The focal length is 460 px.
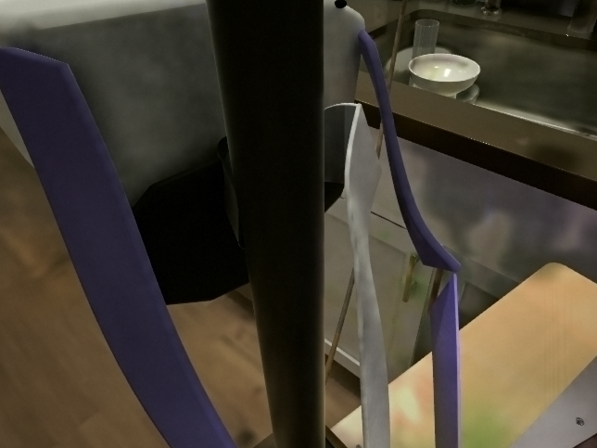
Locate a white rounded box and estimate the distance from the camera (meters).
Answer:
[83,56], 0.131 meters

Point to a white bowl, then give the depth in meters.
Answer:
(433, 78), 1.058 meters

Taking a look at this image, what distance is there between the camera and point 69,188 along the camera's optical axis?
0.125 metres

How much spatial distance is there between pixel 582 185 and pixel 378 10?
715 millimetres

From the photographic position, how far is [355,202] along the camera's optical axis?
12.0 cm

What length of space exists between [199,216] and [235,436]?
4.044ft

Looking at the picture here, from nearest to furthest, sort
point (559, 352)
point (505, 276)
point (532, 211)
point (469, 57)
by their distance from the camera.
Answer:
point (559, 352) → point (532, 211) → point (505, 276) → point (469, 57)

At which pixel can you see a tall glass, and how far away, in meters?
[425, 35], 1.057 meters

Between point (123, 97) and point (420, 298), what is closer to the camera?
point (123, 97)

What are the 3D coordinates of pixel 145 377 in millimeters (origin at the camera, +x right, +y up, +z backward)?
(-45, -45, -133)

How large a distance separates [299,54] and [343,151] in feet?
0.139

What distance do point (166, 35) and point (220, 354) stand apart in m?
1.397

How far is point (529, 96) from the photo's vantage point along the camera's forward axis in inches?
40.49

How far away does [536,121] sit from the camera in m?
1.040

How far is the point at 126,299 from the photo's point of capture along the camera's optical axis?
12.9cm

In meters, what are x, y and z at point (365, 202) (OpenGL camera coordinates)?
(0.020, 0.006, -0.137)

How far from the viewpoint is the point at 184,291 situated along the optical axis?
18.4cm

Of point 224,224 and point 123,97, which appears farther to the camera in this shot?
point 224,224

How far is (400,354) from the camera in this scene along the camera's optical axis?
41.14 inches

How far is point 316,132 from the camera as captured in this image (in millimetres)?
131
